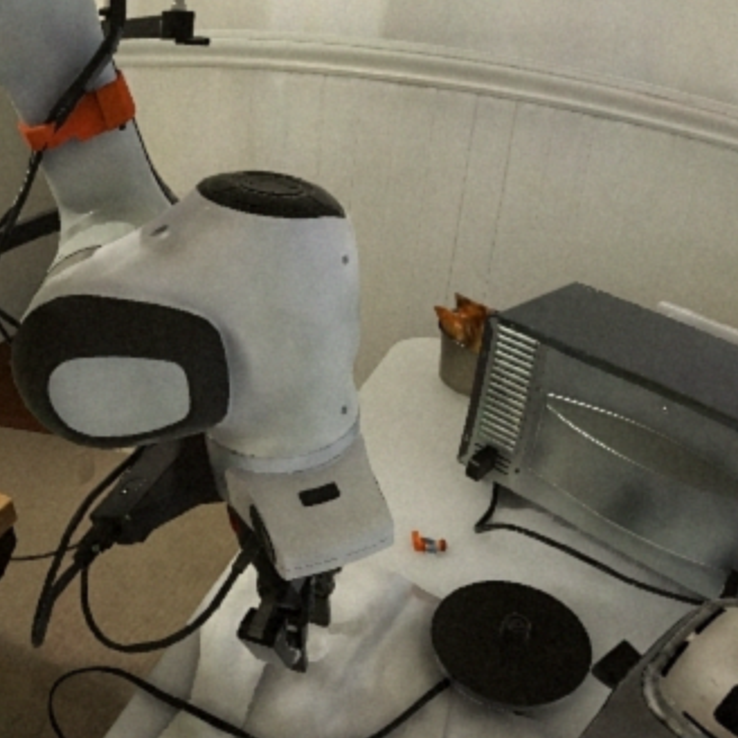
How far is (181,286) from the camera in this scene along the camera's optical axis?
29.4cm

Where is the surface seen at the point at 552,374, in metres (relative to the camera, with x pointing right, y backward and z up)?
(0.181, -0.658, -0.004)

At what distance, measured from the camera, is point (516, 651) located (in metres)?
0.519

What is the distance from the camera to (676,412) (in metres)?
0.577

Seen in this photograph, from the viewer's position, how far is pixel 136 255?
295 mm

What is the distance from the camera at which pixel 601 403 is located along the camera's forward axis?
0.628 metres

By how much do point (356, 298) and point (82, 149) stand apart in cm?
18.2

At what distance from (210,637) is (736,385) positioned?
0.535 meters

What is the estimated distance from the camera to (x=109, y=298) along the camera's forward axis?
0.289m

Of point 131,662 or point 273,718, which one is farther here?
point 131,662

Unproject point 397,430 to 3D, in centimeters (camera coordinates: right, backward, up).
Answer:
(3.5, -85.9, -7.8)

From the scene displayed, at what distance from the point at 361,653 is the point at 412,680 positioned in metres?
0.047

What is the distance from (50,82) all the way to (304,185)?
15.6 cm

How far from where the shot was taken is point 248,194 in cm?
29.1

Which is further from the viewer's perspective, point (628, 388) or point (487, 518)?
point (487, 518)

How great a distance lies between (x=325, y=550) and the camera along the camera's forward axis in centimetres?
32.6

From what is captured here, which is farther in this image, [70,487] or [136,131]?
[70,487]

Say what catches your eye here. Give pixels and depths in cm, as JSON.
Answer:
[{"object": "grey toaster oven", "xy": [588, 444], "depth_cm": 61.9}]
